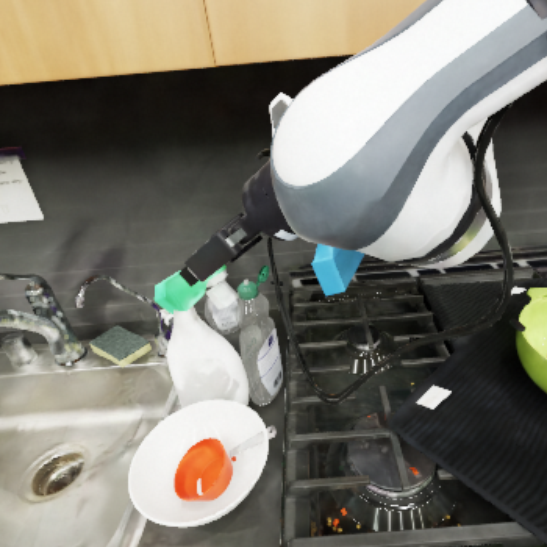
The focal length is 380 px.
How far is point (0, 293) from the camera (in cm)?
84.7
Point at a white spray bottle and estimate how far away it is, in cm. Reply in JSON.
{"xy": [211, 353], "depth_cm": 55.1}
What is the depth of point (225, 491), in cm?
50.9
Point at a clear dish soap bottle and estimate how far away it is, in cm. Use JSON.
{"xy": [263, 328], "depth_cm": 58.9}
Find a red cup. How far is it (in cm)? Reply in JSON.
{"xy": [213, 474], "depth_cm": 52.7}
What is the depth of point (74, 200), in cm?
75.0
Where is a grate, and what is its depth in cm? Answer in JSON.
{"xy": [294, 486], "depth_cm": 41.5}
